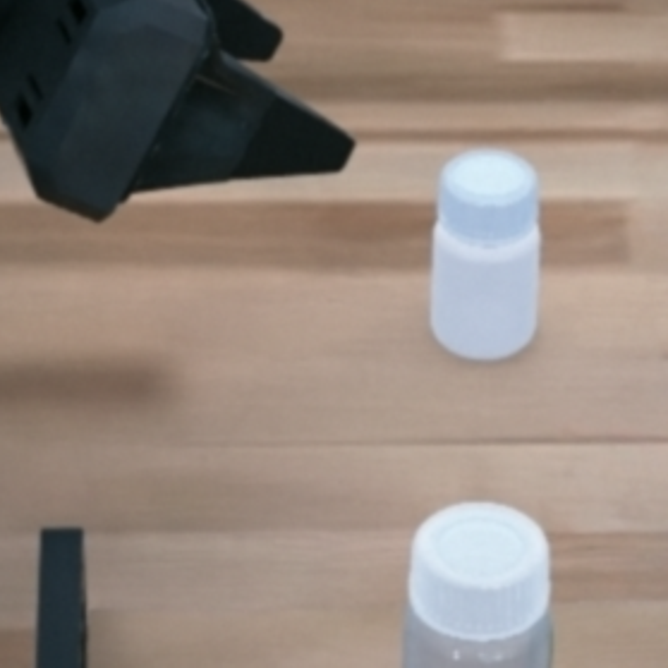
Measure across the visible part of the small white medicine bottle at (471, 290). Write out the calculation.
Actual span ≈ 3.3 cm
Opposite edges: (431, 290), (535, 292)
Span in the image = √((535 - 431)² + (292 - 290)²) = 104 px
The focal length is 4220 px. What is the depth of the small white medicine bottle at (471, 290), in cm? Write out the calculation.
Distance = focal length · actual span / span in the image = 4220 · 3.3 / 104 = 133.9 cm
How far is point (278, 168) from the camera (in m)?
1.147
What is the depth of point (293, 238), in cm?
140.9
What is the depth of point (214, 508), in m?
1.293
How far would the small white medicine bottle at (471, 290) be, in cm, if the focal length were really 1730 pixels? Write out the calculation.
Distance = focal length · actual span / span in the image = 1730 · 3.3 / 104 = 54.9 cm
